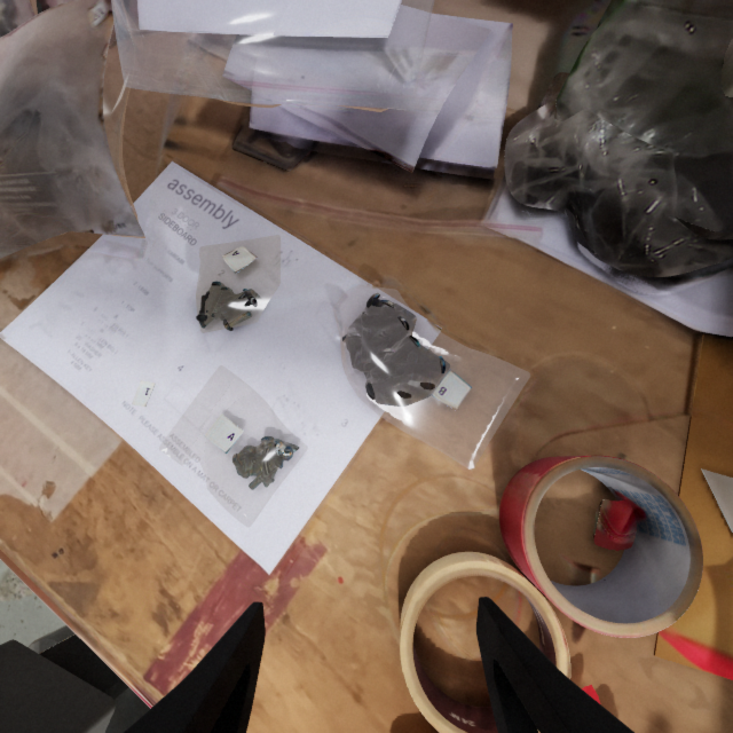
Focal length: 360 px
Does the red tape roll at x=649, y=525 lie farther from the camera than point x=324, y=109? no
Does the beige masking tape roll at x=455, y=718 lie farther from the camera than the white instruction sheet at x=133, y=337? no
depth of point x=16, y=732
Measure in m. 0.349
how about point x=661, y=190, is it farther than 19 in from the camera no
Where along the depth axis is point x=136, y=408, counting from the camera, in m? 0.288
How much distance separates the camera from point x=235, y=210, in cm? 32.4
